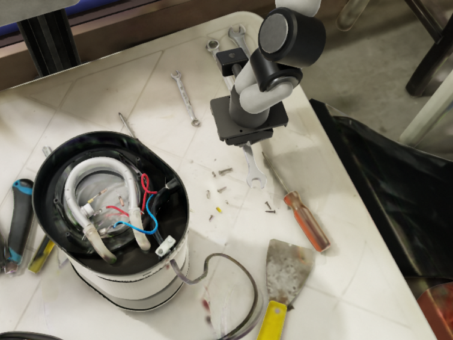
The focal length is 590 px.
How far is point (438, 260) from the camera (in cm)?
153.4
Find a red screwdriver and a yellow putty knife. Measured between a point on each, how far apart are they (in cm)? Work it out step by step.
Red screwdriver: at (322, 242), depth ≈ 91.2 cm
Yellow putty knife: at (285, 286), depth ≈ 90.5 cm
Difference across the image ≈ 8.9 cm
Depth difference = 91.2 − 90.5 = 0.7 cm
Distance = √(difference across the image² + depth difference²) = √(8.9² + 0.7²) = 8.9 cm
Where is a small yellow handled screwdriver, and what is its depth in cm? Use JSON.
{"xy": [32, 266], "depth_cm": 91.3}
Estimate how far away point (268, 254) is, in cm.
92.6
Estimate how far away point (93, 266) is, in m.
0.73
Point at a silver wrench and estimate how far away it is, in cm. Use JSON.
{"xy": [252, 176], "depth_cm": 92.2}
